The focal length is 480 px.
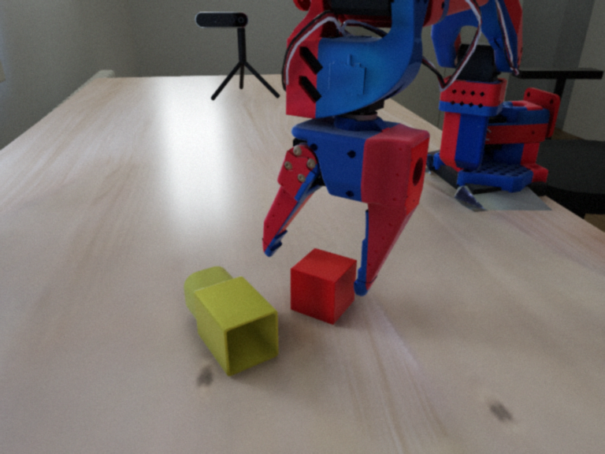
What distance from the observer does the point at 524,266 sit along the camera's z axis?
1.160 ft

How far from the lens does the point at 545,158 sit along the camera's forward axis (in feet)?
4.633

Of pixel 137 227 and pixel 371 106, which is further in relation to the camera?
pixel 137 227

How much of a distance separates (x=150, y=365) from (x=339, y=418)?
10.5cm

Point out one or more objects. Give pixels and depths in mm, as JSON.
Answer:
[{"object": "hollow yellow block", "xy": [224, 314], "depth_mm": 248}, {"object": "red cube", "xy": [327, 270], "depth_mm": 287}]

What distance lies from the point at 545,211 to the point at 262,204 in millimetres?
261

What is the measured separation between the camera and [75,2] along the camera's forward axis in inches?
65.44

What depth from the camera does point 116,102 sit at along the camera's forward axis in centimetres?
84.8

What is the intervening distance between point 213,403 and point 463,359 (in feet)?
0.446

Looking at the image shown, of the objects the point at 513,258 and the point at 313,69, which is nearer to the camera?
the point at 313,69

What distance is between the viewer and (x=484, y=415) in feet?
0.752

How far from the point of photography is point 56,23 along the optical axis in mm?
1426

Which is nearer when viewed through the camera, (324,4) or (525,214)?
(324,4)

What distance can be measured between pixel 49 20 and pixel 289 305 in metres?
1.419

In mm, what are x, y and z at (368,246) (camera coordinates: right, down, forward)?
(36, 11, 264)

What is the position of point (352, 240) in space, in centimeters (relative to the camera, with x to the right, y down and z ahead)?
(4.1, 1.1, 38.9)

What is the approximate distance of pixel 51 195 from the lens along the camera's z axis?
0.470 metres

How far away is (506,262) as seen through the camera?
0.359 meters
